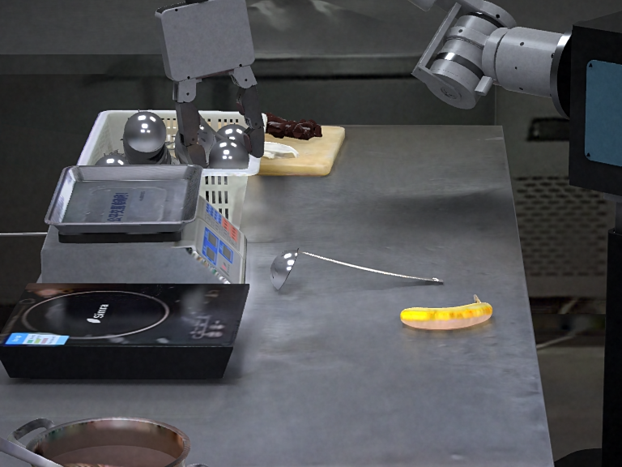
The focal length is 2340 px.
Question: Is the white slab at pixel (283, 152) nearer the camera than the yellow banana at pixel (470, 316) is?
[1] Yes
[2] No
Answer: 2

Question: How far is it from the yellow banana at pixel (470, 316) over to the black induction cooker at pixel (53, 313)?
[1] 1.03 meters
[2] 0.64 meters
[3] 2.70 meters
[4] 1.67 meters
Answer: 2

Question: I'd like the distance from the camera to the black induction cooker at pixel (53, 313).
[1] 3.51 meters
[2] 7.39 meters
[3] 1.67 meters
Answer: 1

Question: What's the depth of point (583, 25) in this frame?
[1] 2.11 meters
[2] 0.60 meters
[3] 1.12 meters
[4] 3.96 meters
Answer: 4

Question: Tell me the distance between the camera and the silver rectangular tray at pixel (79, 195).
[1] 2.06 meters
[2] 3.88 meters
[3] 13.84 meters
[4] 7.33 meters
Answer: 2

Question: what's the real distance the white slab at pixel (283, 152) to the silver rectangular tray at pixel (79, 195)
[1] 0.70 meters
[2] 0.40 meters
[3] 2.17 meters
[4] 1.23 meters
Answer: 1

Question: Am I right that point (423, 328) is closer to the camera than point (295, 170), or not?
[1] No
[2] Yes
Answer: 2

